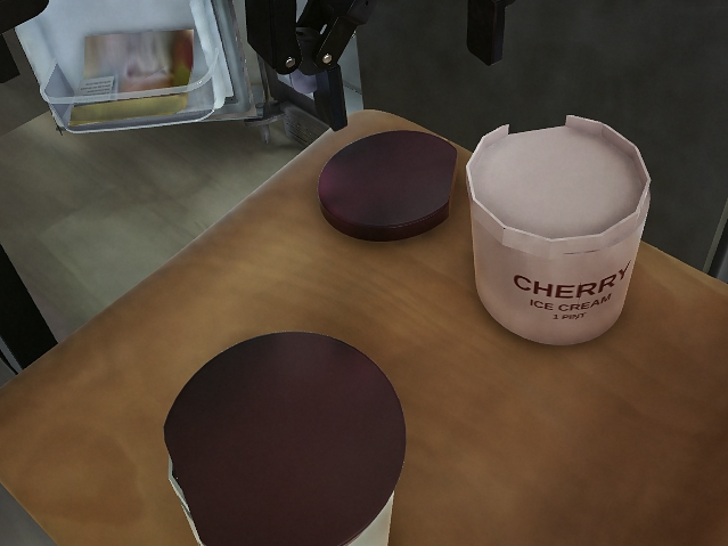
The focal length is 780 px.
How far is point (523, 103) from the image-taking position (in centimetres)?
86.7

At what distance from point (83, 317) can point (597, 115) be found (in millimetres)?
862

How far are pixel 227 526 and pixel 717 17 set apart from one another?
0.604 m

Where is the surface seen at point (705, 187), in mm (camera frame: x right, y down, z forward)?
(341, -85, 780)

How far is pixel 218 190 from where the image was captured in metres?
1.446

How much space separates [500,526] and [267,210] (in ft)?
0.833

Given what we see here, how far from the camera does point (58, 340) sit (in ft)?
4.059

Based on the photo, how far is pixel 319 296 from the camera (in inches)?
18.46

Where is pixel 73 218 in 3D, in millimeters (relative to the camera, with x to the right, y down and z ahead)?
(-527, -99, 1425)

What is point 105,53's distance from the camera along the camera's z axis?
133.1cm

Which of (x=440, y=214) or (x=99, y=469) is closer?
(x=99, y=469)

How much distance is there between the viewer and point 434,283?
0.470 m

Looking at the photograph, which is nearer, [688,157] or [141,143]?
[688,157]

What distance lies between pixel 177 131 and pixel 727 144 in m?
1.116

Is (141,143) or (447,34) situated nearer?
(447,34)

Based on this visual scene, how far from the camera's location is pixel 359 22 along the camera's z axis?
0.339 m

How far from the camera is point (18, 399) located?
0.433 m
